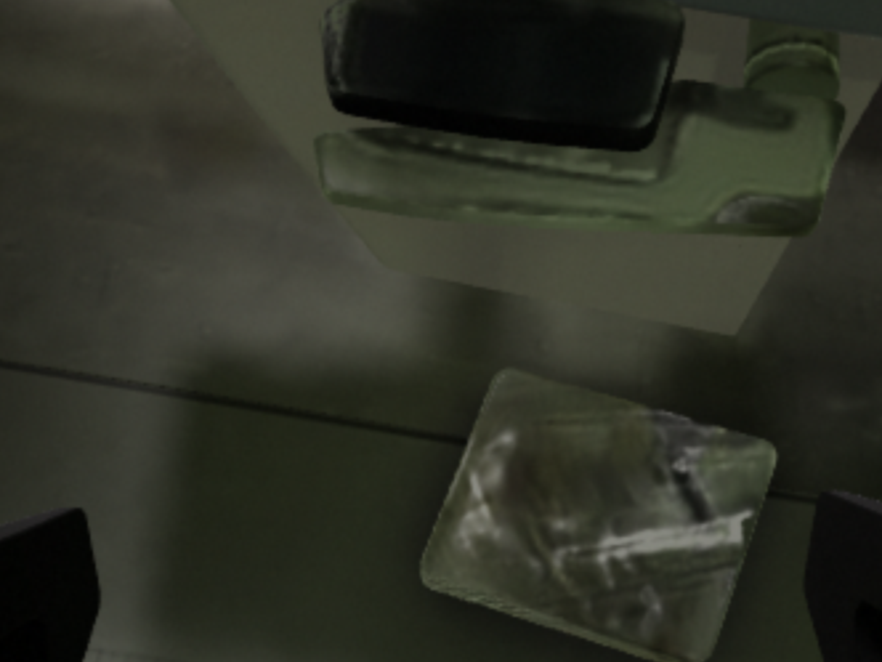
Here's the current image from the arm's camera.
**Question:** Checking: how far is the black rectangular block near (615, 147) from my camera right now, in inches? Round it.
**Answer:** 5 inches

**Question:** 1.3 inches wide hole, the small clear case near (628, 554) pass or not
**Answer:** no

**Question:** what is distance of the small clear case near (628, 554) to the camera
Report lengths in inches. Round it.
**Answer:** 8 inches

